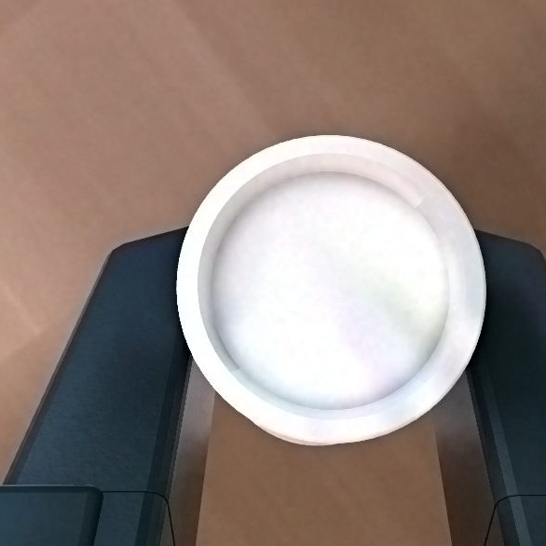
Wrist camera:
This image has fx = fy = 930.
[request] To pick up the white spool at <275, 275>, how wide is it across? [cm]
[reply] 2.9
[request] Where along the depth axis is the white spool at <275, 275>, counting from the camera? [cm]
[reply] 9.1
